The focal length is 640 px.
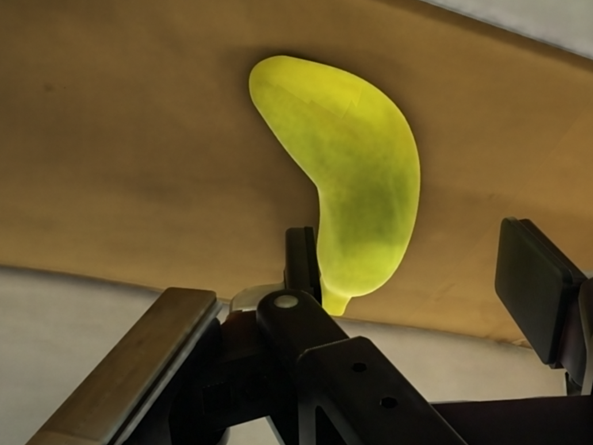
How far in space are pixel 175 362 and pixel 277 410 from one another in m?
0.030

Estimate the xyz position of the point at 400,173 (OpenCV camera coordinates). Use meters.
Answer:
(0.027, -0.013, 0.169)

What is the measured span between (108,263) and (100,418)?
0.496 ft

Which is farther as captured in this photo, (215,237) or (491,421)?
(215,237)

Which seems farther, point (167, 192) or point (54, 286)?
point (54, 286)

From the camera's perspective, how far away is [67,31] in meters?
0.163

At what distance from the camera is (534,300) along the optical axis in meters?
0.144

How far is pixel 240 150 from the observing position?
192 millimetres

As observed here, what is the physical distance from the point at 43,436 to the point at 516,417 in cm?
6.5

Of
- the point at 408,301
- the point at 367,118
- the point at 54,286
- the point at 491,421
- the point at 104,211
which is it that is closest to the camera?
the point at 491,421

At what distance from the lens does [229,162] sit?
0.195 meters

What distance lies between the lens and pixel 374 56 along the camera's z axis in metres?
0.174

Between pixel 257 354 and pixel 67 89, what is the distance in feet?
0.331

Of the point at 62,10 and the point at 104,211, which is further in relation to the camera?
the point at 104,211

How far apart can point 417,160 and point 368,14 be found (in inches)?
1.59

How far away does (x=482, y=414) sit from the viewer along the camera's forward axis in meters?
0.093

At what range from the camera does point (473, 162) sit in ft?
0.666

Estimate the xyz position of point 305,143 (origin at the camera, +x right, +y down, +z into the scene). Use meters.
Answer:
(0.002, -0.020, 0.161)

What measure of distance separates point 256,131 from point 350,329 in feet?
0.362

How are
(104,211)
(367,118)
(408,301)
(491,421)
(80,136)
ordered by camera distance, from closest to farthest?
(491,421)
(367,118)
(80,136)
(104,211)
(408,301)

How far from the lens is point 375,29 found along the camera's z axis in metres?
0.169

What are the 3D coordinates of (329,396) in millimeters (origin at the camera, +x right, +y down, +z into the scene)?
(5, 25, 89)

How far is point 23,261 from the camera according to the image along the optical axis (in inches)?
8.94
